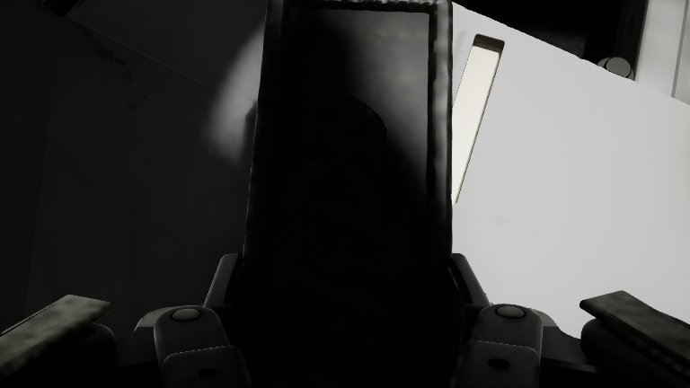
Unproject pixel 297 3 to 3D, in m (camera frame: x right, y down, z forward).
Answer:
(-0.012, -0.050, 0.192)

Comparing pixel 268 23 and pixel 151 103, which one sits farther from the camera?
pixel 151 103

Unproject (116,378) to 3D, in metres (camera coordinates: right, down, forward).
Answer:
(-0.039, 0.031, 0.124)

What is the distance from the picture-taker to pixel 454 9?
0.24m

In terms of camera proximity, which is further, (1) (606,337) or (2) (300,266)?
(2) (300,266)

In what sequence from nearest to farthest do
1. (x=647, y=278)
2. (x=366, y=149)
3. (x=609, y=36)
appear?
(x=366, y=149)
(x=647, y=278)
(x=609, y=36)

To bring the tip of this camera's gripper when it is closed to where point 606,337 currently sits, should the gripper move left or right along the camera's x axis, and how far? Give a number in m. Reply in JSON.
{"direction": "right", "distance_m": 0.045}

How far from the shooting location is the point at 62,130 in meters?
0.23

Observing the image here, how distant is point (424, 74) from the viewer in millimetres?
187

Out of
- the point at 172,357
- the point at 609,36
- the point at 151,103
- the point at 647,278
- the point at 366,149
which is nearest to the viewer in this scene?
the point at 172,357

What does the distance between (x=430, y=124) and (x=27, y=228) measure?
0.420 feet

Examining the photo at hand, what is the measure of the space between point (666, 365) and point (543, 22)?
0.818ft

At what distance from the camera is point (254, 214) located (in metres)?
0.17

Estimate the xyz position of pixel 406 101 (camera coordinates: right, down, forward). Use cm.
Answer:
(1.6, -2.4, 18.4)

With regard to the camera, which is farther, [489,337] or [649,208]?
[649,208]

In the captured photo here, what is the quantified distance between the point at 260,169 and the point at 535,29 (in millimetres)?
203

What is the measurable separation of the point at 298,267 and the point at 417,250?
0.03 metres

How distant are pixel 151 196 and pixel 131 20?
0.06 metres

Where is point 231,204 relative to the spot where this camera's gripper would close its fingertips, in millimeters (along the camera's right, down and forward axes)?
(-35, -20, 41)

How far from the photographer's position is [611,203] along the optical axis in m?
0.22

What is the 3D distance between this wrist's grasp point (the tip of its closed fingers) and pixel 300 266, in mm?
17

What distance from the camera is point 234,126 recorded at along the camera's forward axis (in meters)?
0.23

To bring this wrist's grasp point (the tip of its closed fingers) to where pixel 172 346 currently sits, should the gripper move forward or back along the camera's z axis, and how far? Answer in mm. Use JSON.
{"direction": "back", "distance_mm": 61}

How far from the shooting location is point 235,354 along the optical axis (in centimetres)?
11.0

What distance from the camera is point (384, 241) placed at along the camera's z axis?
0.568 ft

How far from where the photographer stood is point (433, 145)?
0.18m

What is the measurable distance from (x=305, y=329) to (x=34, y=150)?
0.12 metres
